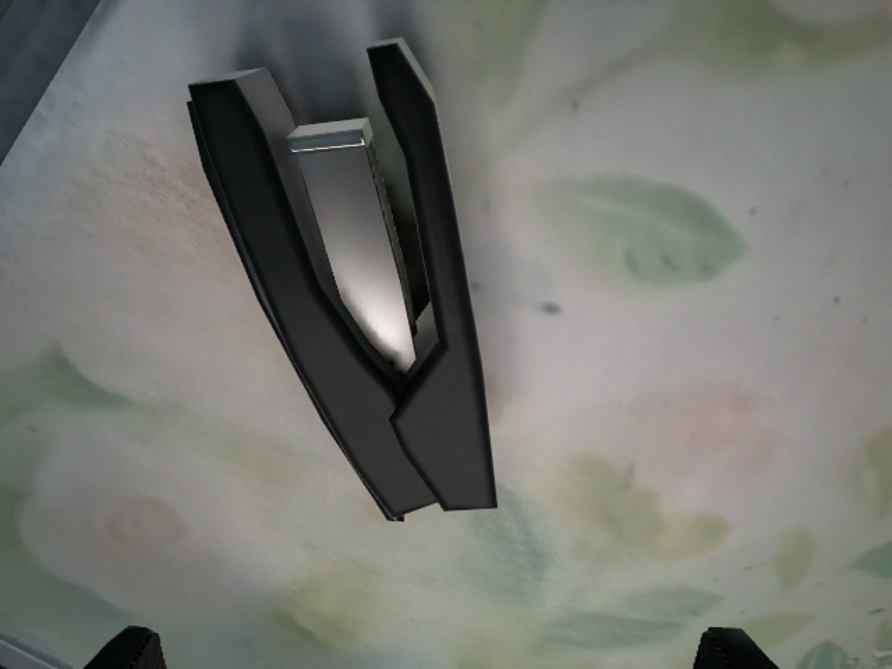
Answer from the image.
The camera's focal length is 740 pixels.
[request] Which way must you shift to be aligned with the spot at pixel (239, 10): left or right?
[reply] Left
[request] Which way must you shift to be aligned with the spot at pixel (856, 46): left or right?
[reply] Right
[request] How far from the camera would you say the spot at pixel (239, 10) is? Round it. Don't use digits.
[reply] Sixteen centimetres
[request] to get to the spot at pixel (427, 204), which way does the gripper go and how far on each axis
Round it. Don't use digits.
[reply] Left by zero centimetres / up by four centimetres / forward by seven centimetres
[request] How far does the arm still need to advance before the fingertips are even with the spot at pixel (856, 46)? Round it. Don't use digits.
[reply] Eleven centimetres
